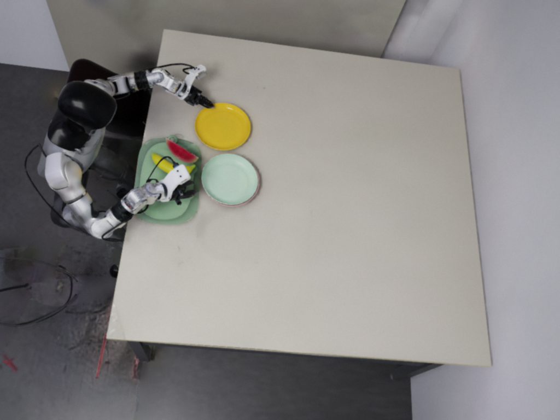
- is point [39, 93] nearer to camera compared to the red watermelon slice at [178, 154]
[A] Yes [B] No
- [B]
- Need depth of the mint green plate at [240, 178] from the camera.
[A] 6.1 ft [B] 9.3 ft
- [A]
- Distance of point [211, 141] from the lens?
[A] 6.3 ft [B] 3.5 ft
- [A]
